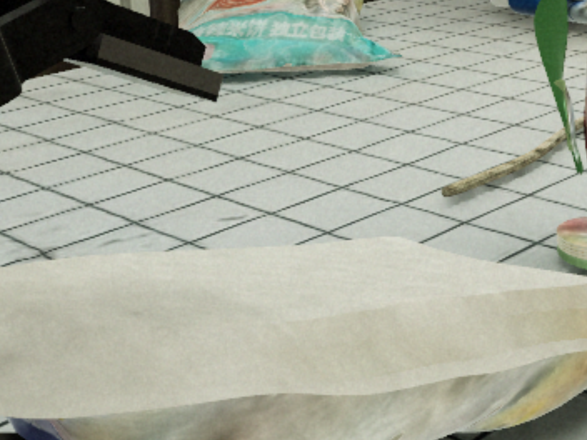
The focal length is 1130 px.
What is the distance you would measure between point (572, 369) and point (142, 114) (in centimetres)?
43.7

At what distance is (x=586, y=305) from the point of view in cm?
33.4

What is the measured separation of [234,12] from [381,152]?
9.76 inches

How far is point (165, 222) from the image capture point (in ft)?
1.72

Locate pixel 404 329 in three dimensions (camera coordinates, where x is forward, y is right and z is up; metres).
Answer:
(0.279, 0.027, -0.027)

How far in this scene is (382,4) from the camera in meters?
1.06

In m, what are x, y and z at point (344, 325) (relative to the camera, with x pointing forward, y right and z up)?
(0.265, 0.012, -0.025)

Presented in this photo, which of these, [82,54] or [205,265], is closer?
[82,54]

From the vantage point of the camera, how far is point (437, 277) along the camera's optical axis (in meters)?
0.33

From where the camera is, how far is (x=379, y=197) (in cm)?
54.5

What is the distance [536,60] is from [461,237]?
1.167 ft

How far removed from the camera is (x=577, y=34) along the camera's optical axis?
893mm

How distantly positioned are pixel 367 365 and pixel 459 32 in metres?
0.69

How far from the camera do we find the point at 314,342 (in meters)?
0.26

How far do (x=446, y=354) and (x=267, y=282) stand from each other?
50 millimetres

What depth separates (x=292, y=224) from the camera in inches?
20.31

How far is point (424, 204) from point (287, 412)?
303 millimetres

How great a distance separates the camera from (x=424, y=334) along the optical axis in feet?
0.93

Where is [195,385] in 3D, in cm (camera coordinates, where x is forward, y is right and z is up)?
(22.7, -1.9, -3.3)
